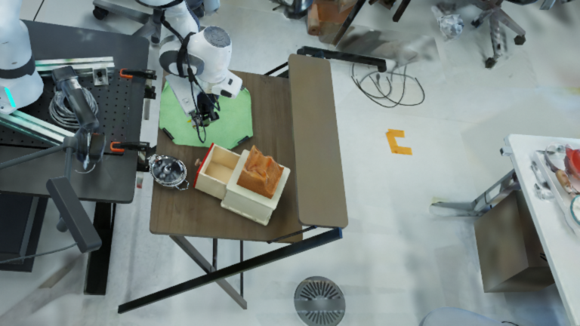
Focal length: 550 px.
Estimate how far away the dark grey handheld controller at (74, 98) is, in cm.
157.4
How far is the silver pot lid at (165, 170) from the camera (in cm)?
154.0
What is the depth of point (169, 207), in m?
1.568
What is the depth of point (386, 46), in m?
3.238
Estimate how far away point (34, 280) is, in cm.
204.5
